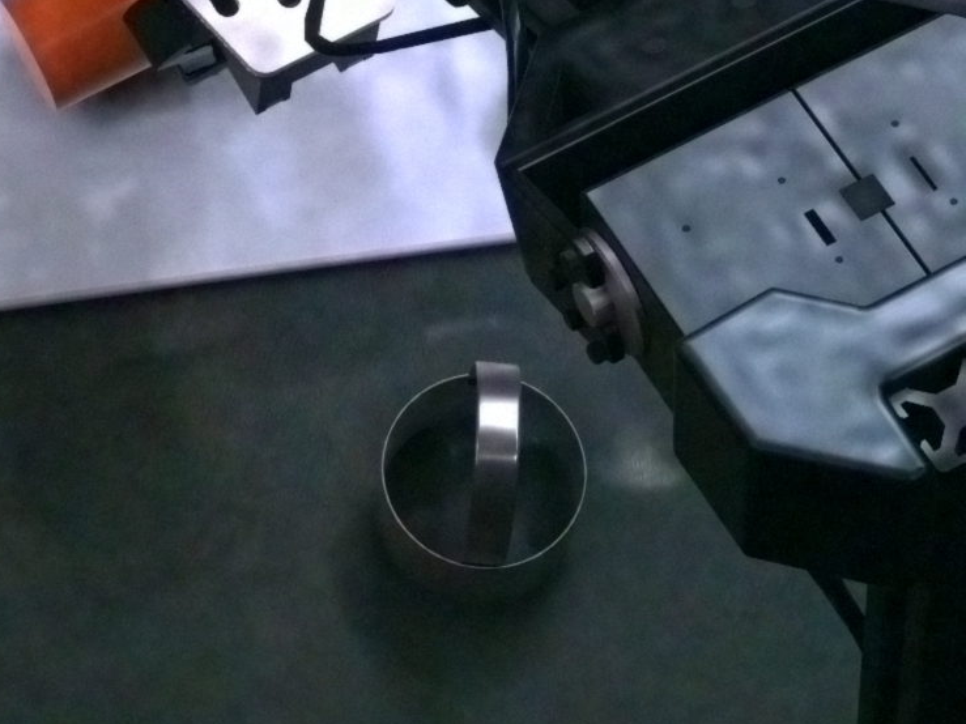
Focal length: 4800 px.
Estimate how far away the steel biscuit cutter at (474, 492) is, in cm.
130.0
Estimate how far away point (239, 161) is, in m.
1.35
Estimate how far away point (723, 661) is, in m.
1.30
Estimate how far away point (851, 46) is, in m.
0.91
